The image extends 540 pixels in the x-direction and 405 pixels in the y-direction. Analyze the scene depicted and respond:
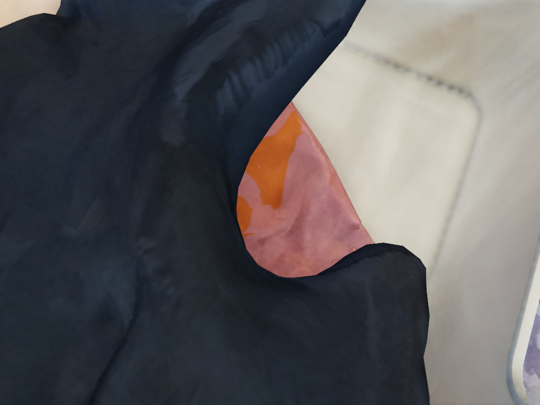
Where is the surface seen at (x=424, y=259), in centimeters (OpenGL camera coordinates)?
(9.4, -3.5, -24.8)

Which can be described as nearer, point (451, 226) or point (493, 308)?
point (493, 308)

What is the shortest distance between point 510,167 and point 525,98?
4.6 cm

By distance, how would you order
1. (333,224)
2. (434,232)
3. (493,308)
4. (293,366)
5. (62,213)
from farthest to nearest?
(434,232)
(333,224)
(493,308)
(62,213)
(293,366)

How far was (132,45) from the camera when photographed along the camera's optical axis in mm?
163

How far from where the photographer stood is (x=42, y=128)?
14.0 cm

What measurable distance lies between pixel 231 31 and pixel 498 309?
0.15 m

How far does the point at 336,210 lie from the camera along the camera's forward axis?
0.740 feet

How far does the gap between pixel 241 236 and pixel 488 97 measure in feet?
0.72

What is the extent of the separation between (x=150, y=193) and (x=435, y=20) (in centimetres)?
21.1

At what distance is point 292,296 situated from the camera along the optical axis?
0.12 m

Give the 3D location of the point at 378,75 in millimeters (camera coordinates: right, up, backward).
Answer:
(75, 88, -283)

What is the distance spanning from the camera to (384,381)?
10.9 centimetres

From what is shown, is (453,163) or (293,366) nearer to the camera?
(293,366)

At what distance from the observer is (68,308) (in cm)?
10.1

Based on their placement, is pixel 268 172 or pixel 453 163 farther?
pixel 453 163

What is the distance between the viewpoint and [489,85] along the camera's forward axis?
26.1 cm

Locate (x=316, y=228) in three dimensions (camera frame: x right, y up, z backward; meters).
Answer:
(0.026, -0.015, -0.231)

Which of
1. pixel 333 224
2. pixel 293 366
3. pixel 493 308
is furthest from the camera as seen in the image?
pixel 333 224

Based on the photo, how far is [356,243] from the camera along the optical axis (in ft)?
0.76

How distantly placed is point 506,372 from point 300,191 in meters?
0.13

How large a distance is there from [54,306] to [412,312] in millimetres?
109

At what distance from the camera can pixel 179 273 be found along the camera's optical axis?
0.10 meters
